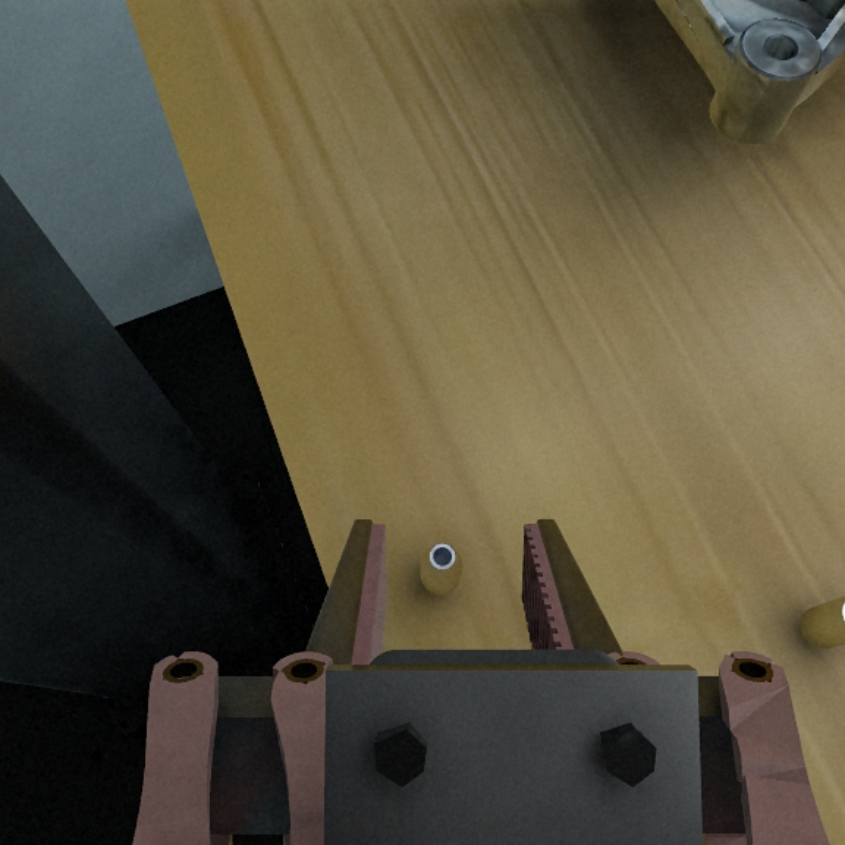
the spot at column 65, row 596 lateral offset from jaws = 16.7 centimetres left.
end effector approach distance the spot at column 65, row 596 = 15.1 centimetres.
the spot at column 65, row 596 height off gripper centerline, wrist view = 9.8 centimetres down.
